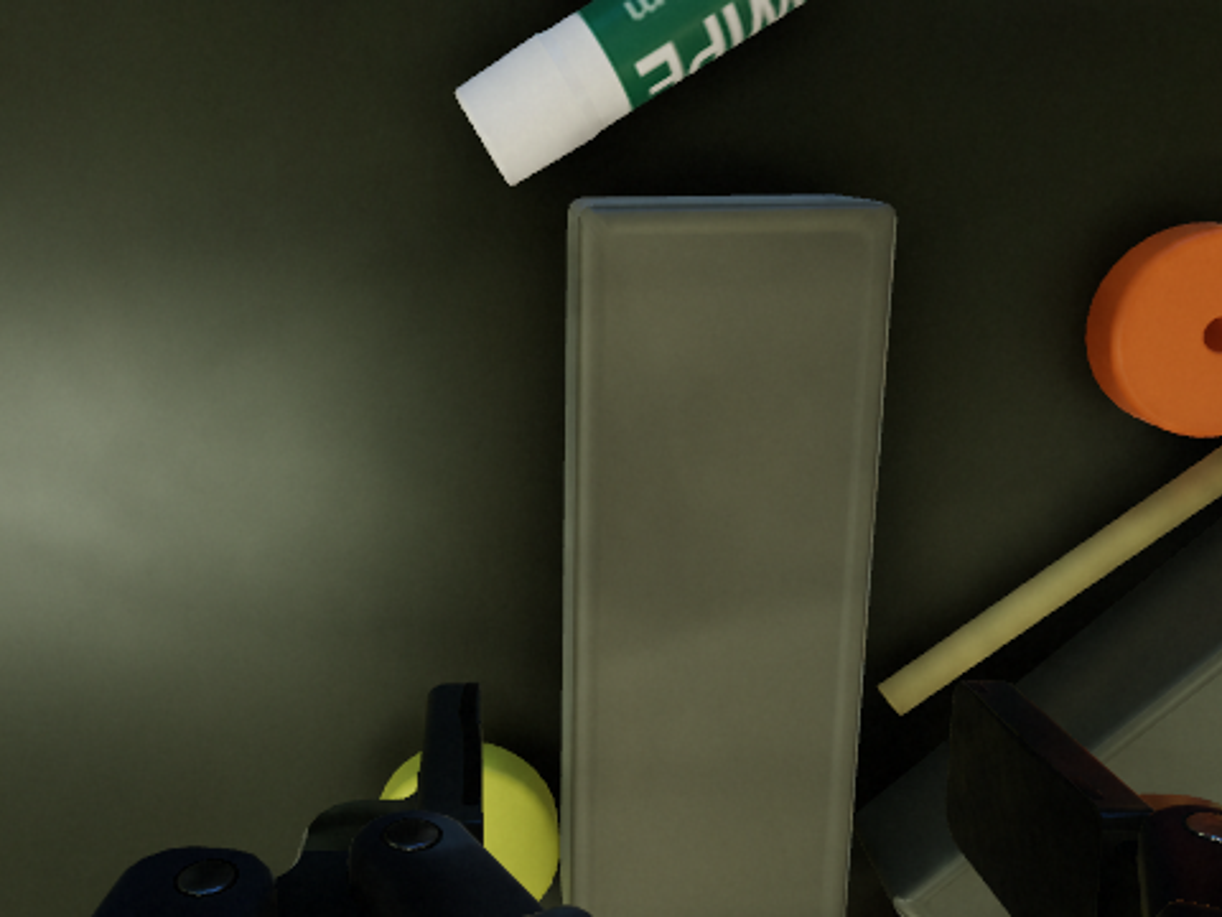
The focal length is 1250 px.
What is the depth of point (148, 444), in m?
0.221
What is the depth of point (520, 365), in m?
0.216
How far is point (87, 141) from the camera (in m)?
0.209
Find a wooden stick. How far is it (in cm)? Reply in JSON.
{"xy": [930, 673], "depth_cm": 22.0}
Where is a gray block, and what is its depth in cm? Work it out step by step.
Pixel: (709, 360)
Opposite edges: (563, 553), (873, 557)
Span in pixels = sqrt((873 - 563)**2 + (557 - 553)**2) = 310 px
Real span ~ 4.7 cm
Distance from the camera = focal length * real span / span in pixels = 1250 * 4.7 / 310 = 19.0 cm
